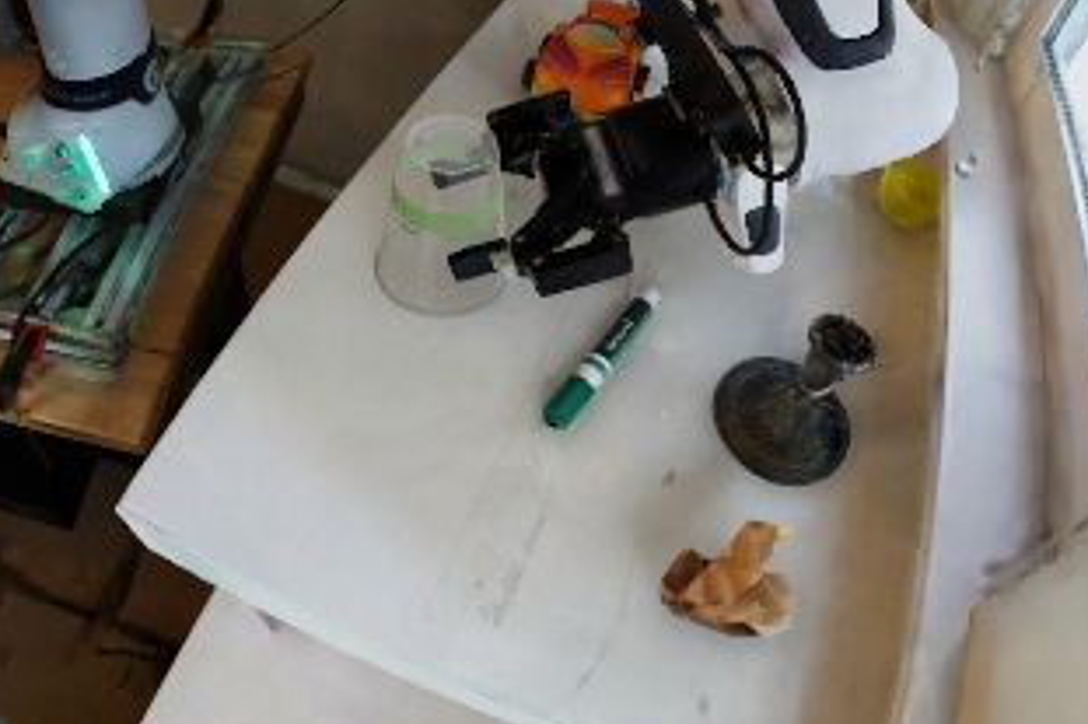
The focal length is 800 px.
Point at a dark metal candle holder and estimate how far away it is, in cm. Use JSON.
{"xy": [760, 438], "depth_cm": 47.4}
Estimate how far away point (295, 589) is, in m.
0.389
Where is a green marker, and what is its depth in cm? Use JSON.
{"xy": [645, 302], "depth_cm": 51.4}
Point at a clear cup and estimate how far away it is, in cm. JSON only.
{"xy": [446, 190], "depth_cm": 43.4}
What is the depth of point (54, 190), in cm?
71.5
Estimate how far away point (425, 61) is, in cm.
154.9
